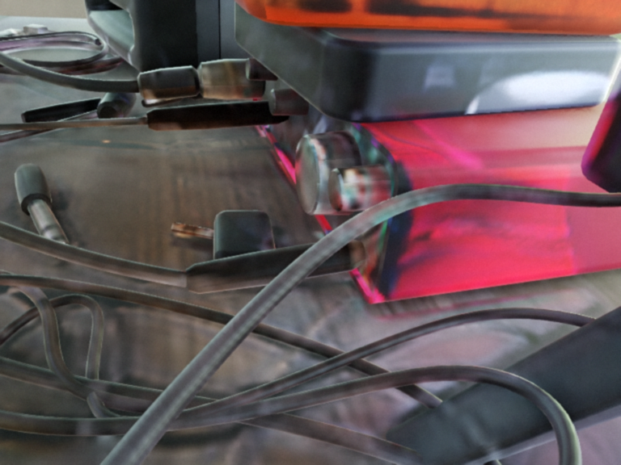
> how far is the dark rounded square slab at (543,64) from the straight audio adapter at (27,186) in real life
16.5 centimetres
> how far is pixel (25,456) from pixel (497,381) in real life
9.1 centimetres
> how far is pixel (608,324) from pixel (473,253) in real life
4.7 centimetres
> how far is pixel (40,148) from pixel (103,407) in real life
15.2 centimetres
